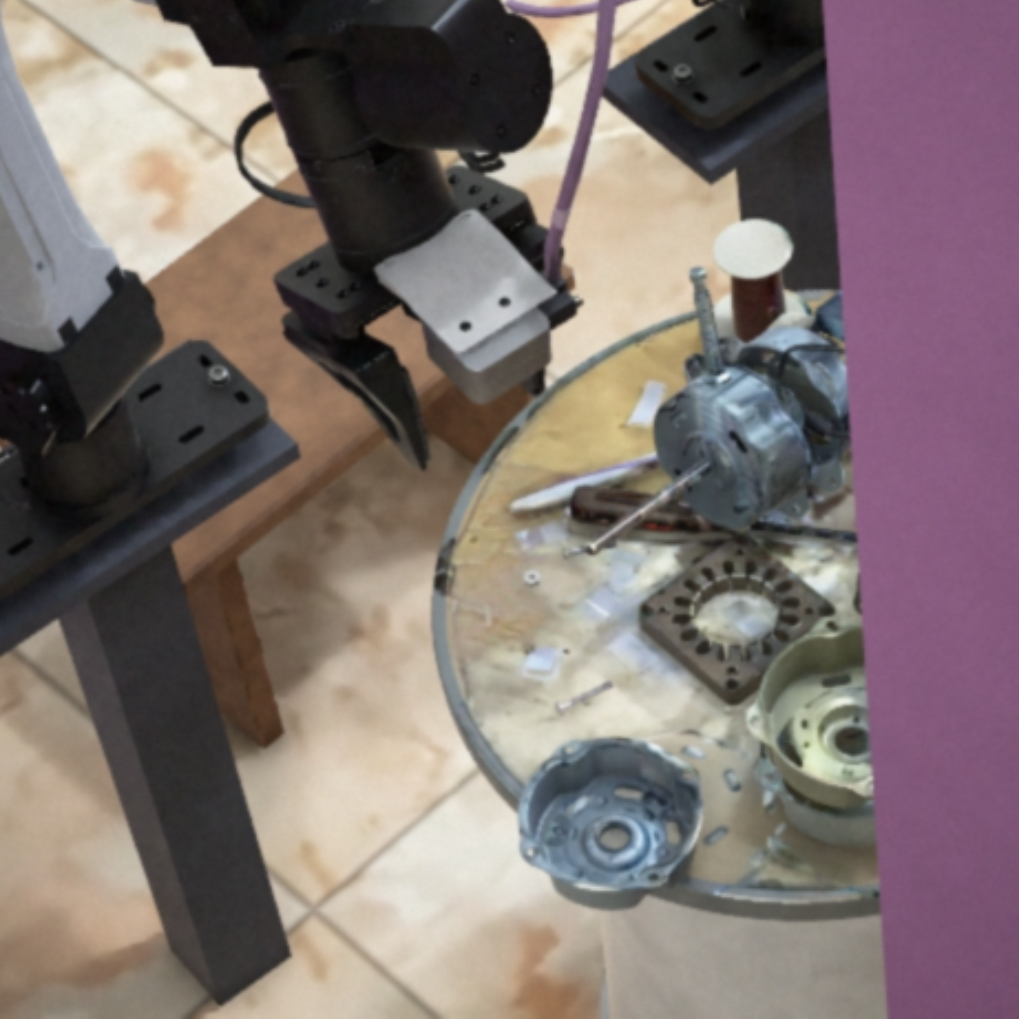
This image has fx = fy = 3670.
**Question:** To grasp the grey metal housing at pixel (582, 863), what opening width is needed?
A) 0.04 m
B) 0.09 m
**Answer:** B

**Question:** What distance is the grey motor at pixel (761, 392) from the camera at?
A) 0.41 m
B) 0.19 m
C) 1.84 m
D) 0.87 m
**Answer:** C

